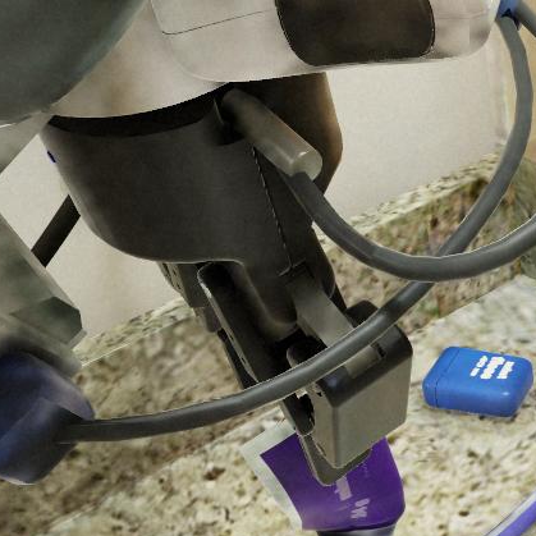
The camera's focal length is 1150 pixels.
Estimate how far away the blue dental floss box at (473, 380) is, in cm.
60.3
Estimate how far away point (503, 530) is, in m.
0.511
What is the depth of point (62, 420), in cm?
21.3
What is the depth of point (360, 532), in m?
0.487
